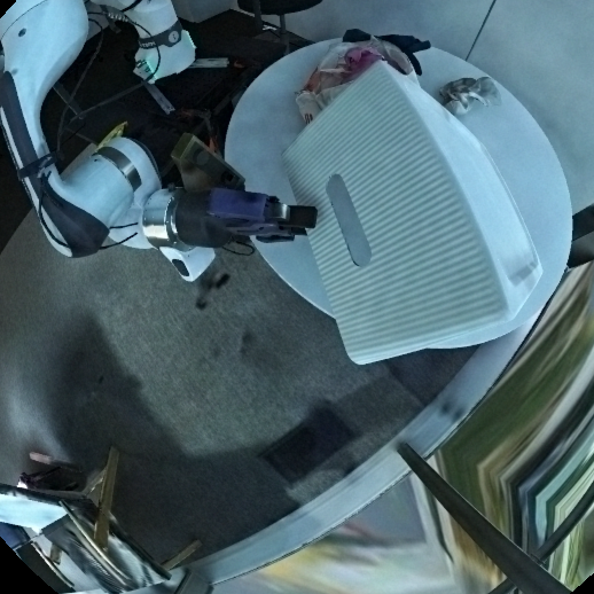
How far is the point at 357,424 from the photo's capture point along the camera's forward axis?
3.803ft

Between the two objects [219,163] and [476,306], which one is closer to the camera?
[476,306]

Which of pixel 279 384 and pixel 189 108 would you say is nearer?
pixel 189 108

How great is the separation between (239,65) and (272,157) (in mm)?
389

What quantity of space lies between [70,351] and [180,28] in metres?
1.686

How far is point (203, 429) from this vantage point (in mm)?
1189

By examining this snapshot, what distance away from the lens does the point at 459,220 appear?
17.2 centimetres

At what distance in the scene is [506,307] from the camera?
6.07 inches

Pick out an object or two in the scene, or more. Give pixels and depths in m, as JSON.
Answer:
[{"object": "white storage container", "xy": [442, 263], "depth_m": 0.188}]

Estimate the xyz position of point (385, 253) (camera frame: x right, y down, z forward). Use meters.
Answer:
(0.075, -0.036, 0.227)

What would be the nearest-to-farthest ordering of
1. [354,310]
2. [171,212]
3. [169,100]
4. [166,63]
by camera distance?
[354,310]
[171,212]
[166,63]
[169,100]

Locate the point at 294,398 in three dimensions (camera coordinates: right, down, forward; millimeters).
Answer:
(-16, 452, 1194)

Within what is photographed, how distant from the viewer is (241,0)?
2.519 feet

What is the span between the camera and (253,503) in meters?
1.118

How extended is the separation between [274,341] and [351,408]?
1.510 ft

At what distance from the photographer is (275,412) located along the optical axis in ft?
3.897

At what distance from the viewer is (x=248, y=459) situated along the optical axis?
115.8 centimetres

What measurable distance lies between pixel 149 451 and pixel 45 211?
140.6 cm
